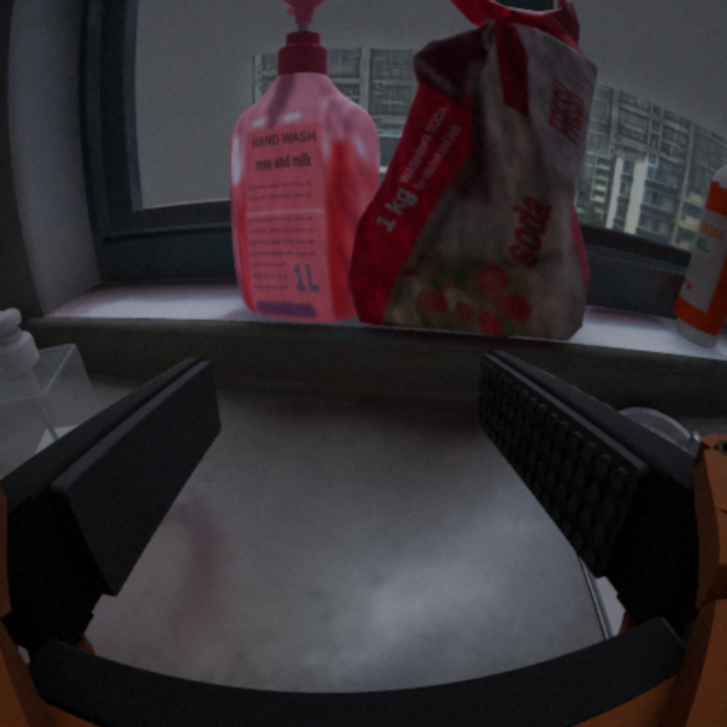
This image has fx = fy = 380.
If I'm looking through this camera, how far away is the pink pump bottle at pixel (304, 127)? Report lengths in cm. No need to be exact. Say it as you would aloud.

twenty centimetres

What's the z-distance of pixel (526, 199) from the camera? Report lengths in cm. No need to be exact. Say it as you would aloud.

twenty-one centimetres

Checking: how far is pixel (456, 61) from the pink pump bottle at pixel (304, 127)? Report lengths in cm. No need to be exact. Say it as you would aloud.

ten centimetres

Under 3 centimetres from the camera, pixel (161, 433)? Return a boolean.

false

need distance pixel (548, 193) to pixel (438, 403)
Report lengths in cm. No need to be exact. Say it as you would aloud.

seventeen centimetres

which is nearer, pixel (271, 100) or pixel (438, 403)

pixel (271, 100)

